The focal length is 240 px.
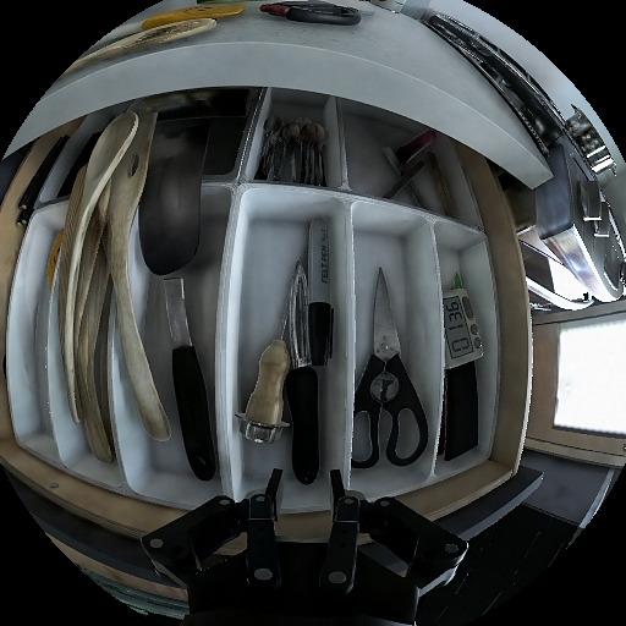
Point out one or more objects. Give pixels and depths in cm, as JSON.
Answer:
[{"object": "wooden-handled utensil", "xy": [262, 428], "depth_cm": 16.4}, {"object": "black scissors", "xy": [393, 404], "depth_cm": 20.2}, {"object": "black handled utensil", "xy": [308, 448], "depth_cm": 18.3}, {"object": "wooden stirring spoon", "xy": [121, 135], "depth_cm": 12.0}, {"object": "wooden utensil", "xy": [94, 239], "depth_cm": 13.1}, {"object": "black turner", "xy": [166, 182], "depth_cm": 15.8}]

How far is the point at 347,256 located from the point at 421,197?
0.170 metres

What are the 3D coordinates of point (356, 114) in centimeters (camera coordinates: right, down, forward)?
(6.7, -30.8, 27.6)

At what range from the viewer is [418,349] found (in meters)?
0.223

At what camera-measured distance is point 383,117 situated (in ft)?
0.919

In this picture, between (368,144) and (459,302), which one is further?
(368,144)

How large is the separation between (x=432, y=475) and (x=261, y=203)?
0.307 meters

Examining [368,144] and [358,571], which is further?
[368,144]

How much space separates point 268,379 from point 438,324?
15.7cm

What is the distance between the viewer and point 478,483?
15.5 centimetres

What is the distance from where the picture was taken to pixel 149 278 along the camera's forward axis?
0.628 feet

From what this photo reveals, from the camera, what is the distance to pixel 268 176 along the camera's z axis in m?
0.228

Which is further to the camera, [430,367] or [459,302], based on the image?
[459,302]

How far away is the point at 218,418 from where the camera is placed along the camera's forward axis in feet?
0.492

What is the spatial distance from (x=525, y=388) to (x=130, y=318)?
366mm

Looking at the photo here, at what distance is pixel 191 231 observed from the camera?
0.560 ft

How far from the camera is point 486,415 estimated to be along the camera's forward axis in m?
0.211

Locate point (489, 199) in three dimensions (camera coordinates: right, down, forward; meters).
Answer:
(0.222, -0.142, 0.219)
